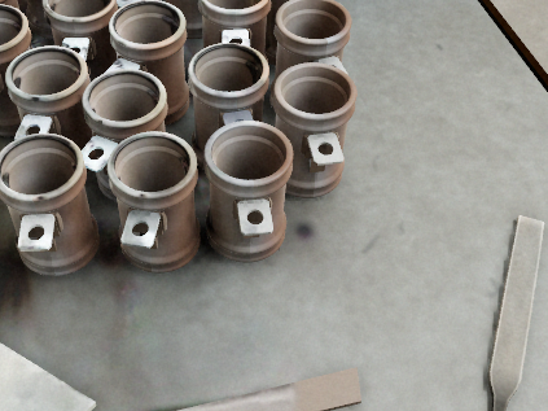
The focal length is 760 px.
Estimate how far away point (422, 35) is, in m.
0.68
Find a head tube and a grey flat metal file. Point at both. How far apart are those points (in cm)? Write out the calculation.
Head tube: at (43, 170), depth ~ 51.3 cm
Grey flat metal file: at (524, 291), depth ~ 51.3 cm
Gap across the image ~ 33.6 cm
Depth gap = 51.3 - 51.3 = 0.0 cm
Total distance = sqrt(gap across the image**2 + depth gap**2) = sqrt(33.6**2 + 0.0**2) = 33.6 cm
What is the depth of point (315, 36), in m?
0.60
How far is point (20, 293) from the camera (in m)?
0.52
